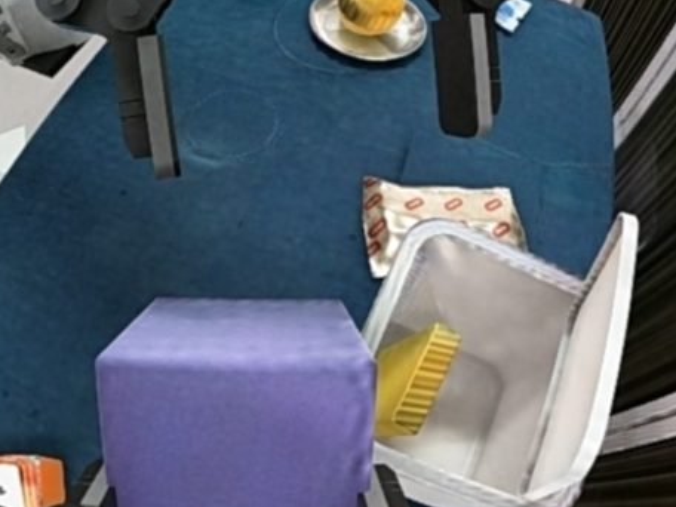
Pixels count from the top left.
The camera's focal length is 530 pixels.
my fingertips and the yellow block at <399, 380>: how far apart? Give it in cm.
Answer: Approximately 19.4 centimetres.
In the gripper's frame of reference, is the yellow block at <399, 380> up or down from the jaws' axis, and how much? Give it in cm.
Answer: Down 3.4 centimetres.
